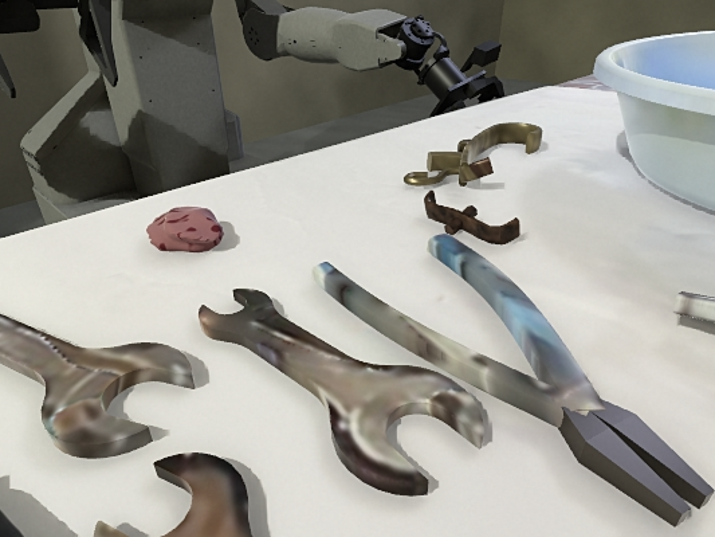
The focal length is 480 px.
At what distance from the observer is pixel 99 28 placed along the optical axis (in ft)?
1.353

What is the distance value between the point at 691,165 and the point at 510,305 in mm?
186

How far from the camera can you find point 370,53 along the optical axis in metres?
0.870

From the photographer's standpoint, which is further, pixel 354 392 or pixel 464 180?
pixel 464 180

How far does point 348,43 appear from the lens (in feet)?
2.948

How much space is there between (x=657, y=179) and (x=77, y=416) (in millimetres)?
374

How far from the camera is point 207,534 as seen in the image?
131 millimetres

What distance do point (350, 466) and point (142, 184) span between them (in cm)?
105.7

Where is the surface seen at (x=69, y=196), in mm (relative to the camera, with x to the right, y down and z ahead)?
(-620, -154, 1025)

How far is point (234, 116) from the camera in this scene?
1.238 m

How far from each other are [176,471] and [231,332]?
6.9 centimetres

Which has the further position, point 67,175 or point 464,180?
point 67,175

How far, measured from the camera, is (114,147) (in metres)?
1.052

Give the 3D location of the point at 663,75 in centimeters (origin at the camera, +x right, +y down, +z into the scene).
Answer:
(27.2, -17.1, 43.7)

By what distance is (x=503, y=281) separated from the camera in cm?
23.1

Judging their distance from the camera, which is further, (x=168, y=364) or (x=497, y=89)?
(x=497, y=89)

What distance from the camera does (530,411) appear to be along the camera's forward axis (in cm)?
17.1
